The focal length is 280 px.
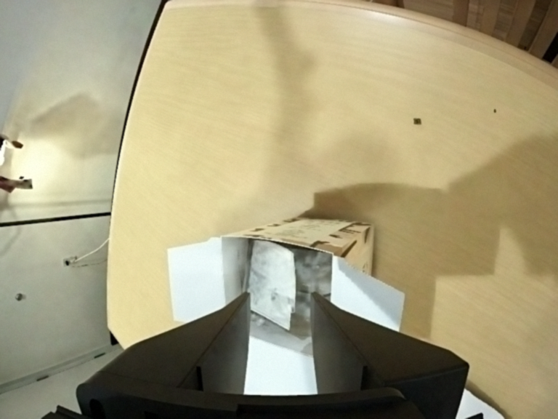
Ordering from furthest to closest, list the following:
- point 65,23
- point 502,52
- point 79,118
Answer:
point 79,118, point 65,23, point 502,52

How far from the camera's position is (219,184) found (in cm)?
32.4

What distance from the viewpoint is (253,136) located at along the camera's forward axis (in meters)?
0.293

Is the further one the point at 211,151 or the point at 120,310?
the point at 120,310

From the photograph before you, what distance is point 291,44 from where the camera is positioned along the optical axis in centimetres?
25.8

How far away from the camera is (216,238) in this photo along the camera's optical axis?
18.6 centimetres

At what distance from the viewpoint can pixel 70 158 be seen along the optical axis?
1.392 m

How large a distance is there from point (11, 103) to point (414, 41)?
1.770 m

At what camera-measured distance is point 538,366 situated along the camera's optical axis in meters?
0.154

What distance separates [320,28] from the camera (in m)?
0.240

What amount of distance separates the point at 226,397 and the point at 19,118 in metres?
1.798

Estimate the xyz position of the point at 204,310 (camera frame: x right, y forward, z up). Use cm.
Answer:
(-5.5, 19.3, -7.4)

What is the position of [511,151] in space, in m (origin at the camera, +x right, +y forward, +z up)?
(0.188, 0.168, 0.047)

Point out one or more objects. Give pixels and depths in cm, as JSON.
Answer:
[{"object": "open box", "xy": [213, 273], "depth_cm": 18.9}]

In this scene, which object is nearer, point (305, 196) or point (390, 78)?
point (390, 78)

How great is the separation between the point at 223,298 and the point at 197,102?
256 mm

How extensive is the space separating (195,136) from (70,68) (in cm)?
153.8

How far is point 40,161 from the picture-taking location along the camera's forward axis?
1.221 meters
